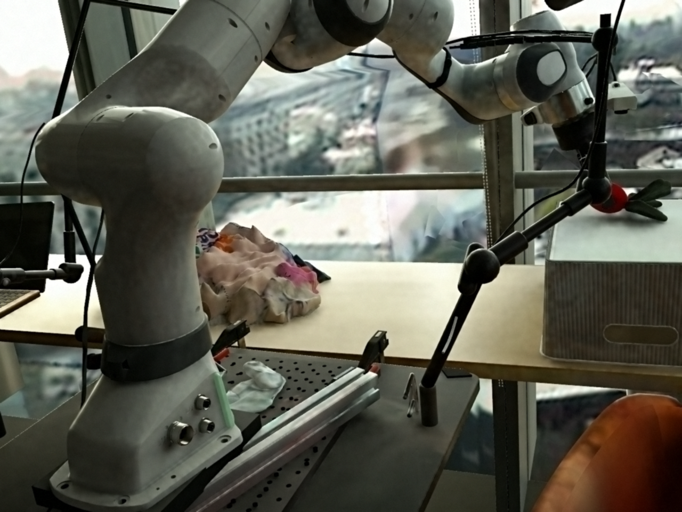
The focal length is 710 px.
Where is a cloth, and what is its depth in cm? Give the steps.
Location: (266, 294)
Endpoints: (229, 302), (320, 297)
Size in the image = √((320 − 229)² + (302 − 297)²) = 91 px
Actual size ≈ 17.6 cm
Distance = focal length × actual size ÷ size in the image = 710 × 17.6 ÷ 91 = 137.3 cm
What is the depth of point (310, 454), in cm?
88.9
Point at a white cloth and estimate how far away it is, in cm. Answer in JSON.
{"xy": [260, 392], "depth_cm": 103.1}
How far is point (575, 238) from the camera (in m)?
1.157
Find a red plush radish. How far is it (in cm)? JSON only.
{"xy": [634, 202], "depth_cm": 118.2}
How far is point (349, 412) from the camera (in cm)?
94.8
